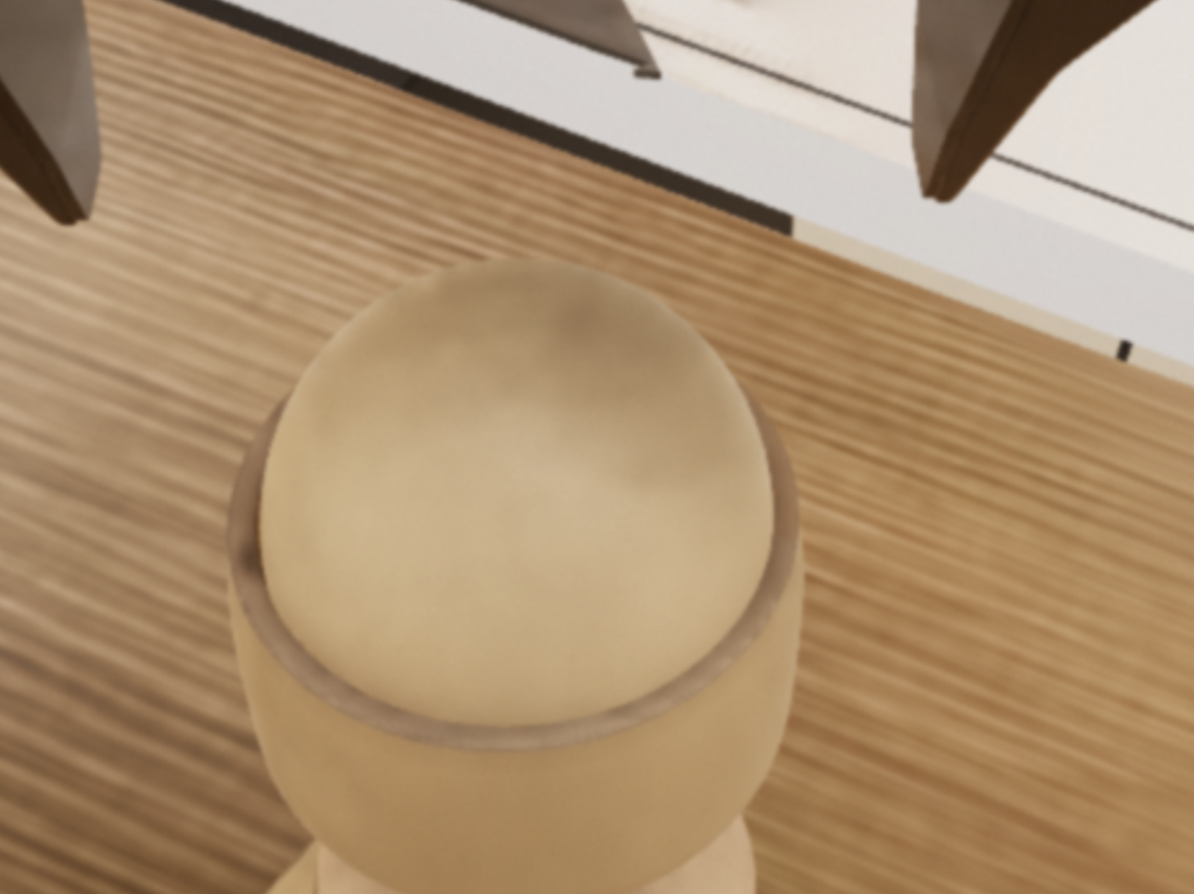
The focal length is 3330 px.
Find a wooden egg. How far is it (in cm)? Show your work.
Location: (503, 429)
Edge pixels: (261, 493), (771, 493)
Apparent size = 771 - 261 = 510 px
True size ≈ 4.0 cm
Distance from the camera = focal length × true size / apparent size = 3330 × 4.0 / 510 = 26.1 cm
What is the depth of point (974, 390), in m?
0.458
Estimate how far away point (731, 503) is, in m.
0.262
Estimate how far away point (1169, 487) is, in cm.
44.8
